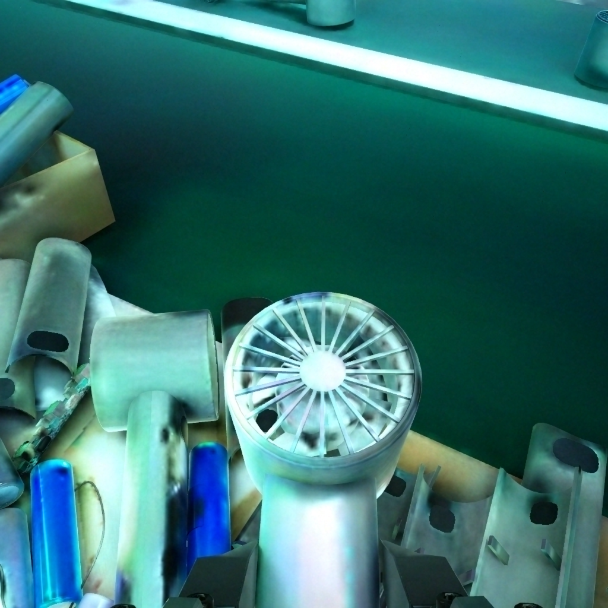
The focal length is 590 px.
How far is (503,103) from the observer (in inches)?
20.92

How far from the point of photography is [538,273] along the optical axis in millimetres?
389

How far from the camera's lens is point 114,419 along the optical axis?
0.879 feet

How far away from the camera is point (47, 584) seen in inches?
9.02

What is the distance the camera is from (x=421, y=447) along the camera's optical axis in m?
0.293

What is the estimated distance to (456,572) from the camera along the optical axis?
0.233 metres

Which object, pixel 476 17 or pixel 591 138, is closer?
pixel 591 138

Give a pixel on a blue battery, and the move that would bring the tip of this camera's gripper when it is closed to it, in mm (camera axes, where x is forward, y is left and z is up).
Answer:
(50, 572), offset (62, 104, -35)

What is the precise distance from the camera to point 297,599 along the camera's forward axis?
145mm

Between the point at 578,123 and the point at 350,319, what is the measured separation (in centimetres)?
42.6

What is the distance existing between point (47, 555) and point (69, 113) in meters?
0.280

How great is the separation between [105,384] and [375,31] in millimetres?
536

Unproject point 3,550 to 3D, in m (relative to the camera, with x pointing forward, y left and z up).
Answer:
(0.238, 0.122, -0.100)

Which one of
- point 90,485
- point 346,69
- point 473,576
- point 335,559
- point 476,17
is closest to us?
point 335,559

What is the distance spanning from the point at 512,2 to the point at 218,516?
707 millimetres

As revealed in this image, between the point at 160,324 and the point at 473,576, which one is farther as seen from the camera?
the point at 160,324

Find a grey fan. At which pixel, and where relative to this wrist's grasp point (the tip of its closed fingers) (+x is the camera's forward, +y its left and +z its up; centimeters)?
(328,386), offset (-0.9, -0.3, 4.9)

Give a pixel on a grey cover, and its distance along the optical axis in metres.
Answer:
(41, 320), 0.310 metres

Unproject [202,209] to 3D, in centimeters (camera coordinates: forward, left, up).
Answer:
(43.7, 7.6, 7.1)

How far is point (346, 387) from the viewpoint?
6.38 inches
